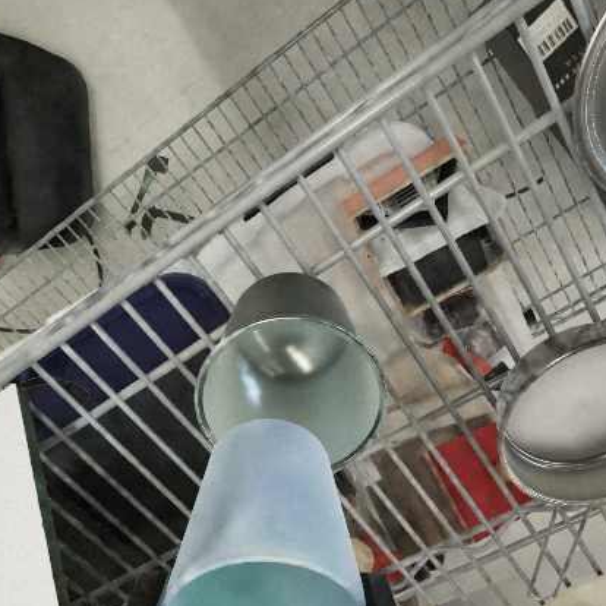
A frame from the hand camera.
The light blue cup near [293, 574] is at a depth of 18.8 centimeters.
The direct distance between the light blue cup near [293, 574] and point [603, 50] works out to 22.6 centimeters.
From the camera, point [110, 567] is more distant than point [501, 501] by 34.4 centimeters.
